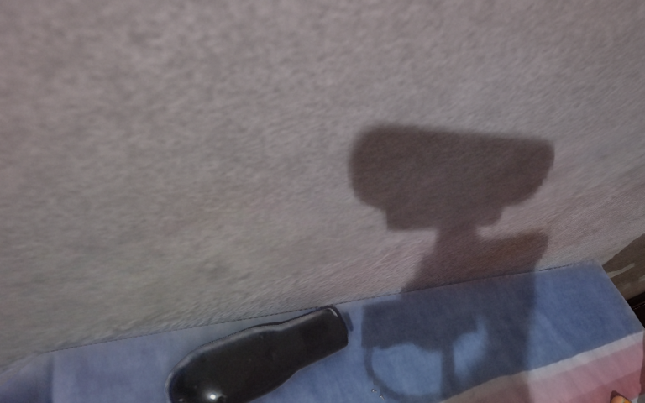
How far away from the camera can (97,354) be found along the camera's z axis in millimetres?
296

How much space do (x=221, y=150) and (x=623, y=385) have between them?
509mm

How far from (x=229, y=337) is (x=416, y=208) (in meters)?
0.15

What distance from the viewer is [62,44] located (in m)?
0.12

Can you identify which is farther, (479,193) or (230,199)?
(479,193)

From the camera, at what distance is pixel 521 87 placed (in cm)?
21.3

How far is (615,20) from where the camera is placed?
7.63 inches

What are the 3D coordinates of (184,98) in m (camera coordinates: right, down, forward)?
(-0.043, -0.032, 0.153)

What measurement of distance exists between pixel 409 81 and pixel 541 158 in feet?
0.46

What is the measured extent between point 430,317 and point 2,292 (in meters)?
0.33

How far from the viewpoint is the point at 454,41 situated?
173mm

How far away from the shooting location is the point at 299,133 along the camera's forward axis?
7.40 inches

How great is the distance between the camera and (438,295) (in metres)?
0.45

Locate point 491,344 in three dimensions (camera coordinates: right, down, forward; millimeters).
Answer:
(154, 130, 449)

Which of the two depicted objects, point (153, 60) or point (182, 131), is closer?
point (153, 60)

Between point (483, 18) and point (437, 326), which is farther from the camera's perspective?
point (437, 326)

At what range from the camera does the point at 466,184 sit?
282mm
